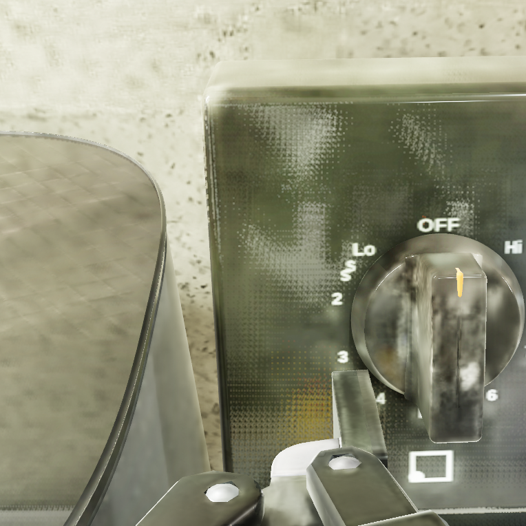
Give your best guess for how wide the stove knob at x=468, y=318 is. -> My estimate is 2.0 in.
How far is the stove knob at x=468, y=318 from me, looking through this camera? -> Estimated at 8.1 in.
